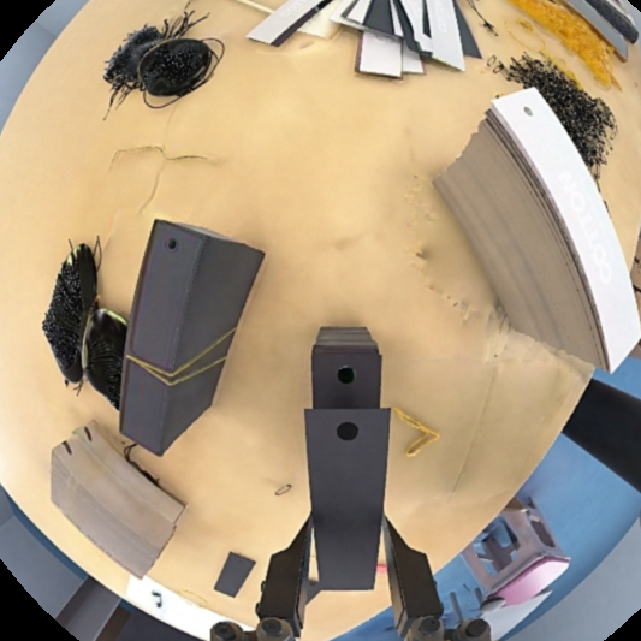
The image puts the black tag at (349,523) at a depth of 108 millimetres.
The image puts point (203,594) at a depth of 268 millimetres.
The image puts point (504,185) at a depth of 99 millimetres.
